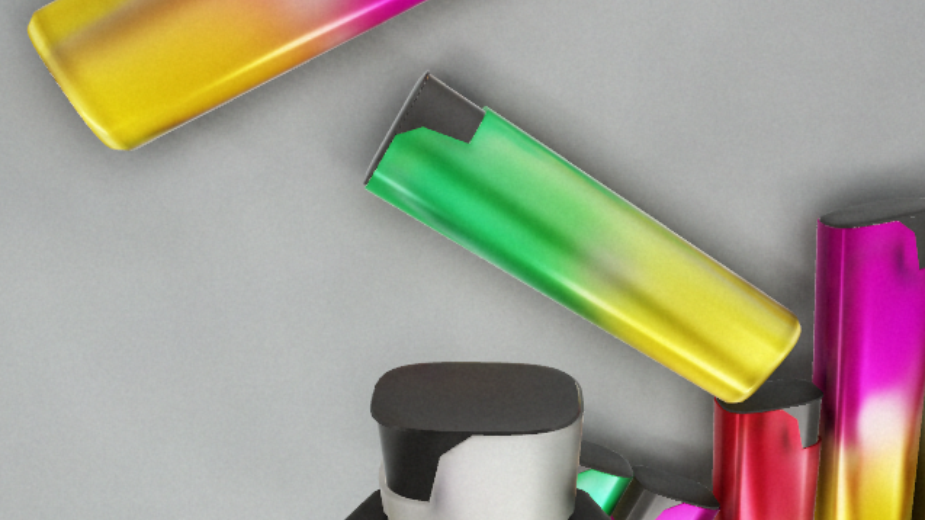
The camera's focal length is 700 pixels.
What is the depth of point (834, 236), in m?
0.122
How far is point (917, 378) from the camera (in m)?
0.134
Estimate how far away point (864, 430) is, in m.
0.137
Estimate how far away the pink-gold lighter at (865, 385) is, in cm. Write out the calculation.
True size ~ 2.1 cm
Edges: (813, 382), (924, 390)
Size in the image = sqrt((924 - 813)**2 + (390 - 382)**2) = 111 px
Depth = focal length * true size / size in the image = 700 * 2.1 / 111 = 13.2 cm
